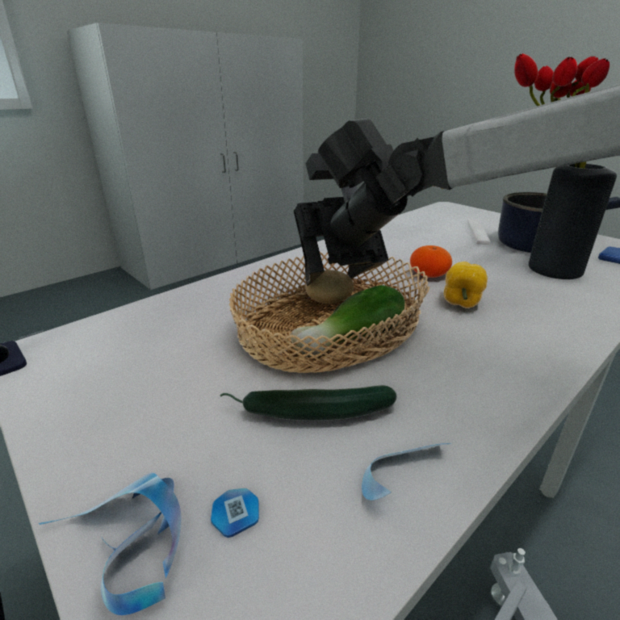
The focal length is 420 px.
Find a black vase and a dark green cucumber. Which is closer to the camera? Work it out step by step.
Black vase: pixel (570, 245), depth ~ 75.2 cm
Dark green cucumber: pixel (303, 400), depth ~ 44.4 cm
Comparison: 44.4 < 75.2
Answer: dark green cucumber
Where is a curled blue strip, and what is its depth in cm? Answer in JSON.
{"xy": [165, 500], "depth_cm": 32.7}
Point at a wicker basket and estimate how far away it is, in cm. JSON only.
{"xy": [279, 315], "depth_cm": 64.9}
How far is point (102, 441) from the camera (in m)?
0.43
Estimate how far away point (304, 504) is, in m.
0.37
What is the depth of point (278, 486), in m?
0.39
